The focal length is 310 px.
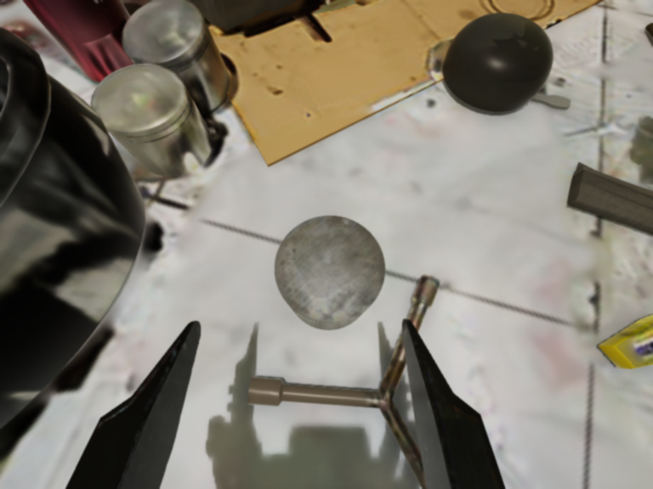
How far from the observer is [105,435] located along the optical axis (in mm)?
75

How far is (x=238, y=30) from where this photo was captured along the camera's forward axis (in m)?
0.27

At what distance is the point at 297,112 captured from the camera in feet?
0.80

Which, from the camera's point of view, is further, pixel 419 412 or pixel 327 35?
pixel 327 35

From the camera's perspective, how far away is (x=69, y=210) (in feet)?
0.43

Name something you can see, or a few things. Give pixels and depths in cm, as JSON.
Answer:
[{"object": "grey piston", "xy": [342, 272], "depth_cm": 14.5}, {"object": "small piston", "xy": [163, 108], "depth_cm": 18.6}, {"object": "dark grey block", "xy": [627, 197], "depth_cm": 21.1}, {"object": "dark grey dome", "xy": [488, 61], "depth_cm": 22.0}]

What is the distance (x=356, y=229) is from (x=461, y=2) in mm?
274

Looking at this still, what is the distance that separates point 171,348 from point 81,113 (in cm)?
12.2

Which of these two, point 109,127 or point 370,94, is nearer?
point 109,127

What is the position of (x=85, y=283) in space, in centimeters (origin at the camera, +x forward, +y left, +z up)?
(15.2, 11.9, -1.9)

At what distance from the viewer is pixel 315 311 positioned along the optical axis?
14.2 cm

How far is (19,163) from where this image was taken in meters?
0.11

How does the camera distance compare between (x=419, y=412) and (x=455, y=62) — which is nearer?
(x=419, y=412)

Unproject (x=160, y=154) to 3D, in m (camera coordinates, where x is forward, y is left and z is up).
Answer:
(0.203, 0.109, 0.060)

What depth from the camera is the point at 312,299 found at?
143 millimetres

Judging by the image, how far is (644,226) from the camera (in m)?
0.21

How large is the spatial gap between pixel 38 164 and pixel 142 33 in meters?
0.14

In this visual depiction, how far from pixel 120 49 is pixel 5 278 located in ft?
0.66
